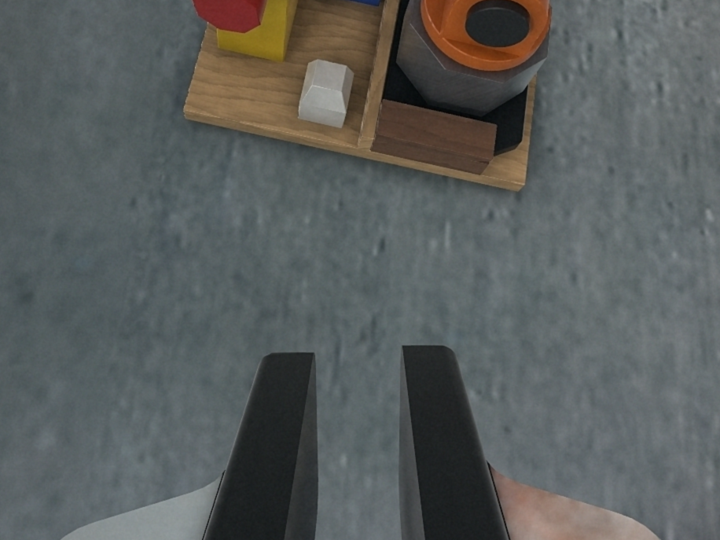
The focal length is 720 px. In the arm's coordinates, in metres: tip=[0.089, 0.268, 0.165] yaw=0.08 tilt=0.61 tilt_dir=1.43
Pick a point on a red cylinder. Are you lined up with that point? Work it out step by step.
Red cylinder: pixel (239, 4)
Spot straight below the gripper: (300, 443)
Error right in the picture ≈ -0.020 m
Error up in the picture ≈ 0.092 m
Picture right, in the arm's axes = (cos(yaw), sin(yaw)) = (cos(0.08), sin(0.08)) = (0.997, 0.080)
Picture up, in the arm's axes = (-sin(yaw), cos(yaw)) = (-0.080, 0.997)
Move = error right · picture right + error up · picture up = -0.020 · (0.997, 0.080) + 0.092 · (-0.080, 0.997) = (-0.027, 0.090) m
Goal = tip + move = (0.089, 0.268) + (-0.027, 0.090) = (0.062, 0.358) m
Distance to move = √((-0.027)² + 0.090²) = 0.094 m
Lined up (within 0.02 m)? 0.094 ≥ 0.02, so no
